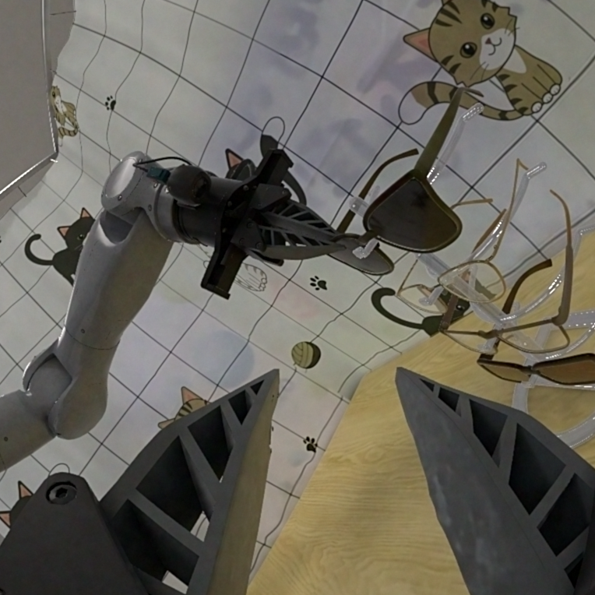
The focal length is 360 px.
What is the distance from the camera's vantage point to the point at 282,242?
0.958 ft

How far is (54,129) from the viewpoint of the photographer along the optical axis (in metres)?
0.718

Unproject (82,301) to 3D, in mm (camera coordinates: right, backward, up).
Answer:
(-256, -375, -5)

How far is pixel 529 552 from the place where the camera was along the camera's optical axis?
0.031 meters

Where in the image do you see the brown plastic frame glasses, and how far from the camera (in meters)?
(564, 367), 0.205 meters

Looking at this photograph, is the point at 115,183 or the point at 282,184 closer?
the point at 282,184

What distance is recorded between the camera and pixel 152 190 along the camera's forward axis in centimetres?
32.5

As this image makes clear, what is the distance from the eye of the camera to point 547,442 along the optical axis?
0.048 metres

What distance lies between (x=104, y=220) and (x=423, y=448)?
0.435 meters

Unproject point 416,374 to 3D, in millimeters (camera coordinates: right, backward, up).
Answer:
(31, -88, -20)

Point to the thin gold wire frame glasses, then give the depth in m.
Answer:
(471, 280), 0.203 m

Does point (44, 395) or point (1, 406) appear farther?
point (44, 395)

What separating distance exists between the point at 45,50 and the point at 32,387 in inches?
27.66

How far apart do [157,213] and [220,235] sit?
0.089 meters

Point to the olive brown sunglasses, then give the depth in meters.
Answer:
[434,227], 0.191 meters

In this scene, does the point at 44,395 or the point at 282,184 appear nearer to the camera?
the point at 282,184

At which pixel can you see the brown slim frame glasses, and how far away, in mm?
[540, 331], 195 mm

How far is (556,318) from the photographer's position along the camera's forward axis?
176 mm

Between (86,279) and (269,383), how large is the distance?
0.378 m

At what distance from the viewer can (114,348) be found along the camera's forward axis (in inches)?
17.08

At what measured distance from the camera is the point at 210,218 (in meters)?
0.290
